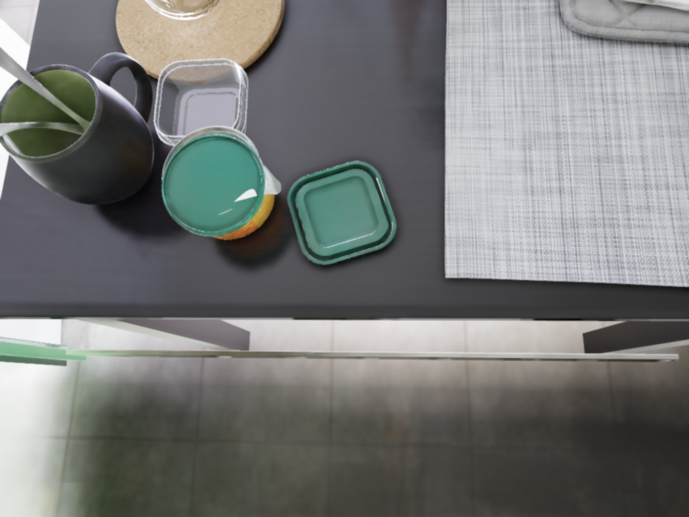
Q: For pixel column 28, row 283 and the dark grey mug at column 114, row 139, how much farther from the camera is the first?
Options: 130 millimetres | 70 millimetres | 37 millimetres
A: 70 millimetres
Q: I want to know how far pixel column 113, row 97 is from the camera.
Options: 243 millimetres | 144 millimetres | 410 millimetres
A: 410 millimetres
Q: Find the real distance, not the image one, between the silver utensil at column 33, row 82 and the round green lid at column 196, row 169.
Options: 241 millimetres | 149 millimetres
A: 149 millimetres
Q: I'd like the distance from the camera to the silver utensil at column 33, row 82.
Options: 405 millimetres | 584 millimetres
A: 405 millimetres
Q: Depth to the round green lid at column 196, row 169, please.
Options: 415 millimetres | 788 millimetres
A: 415 millimetres
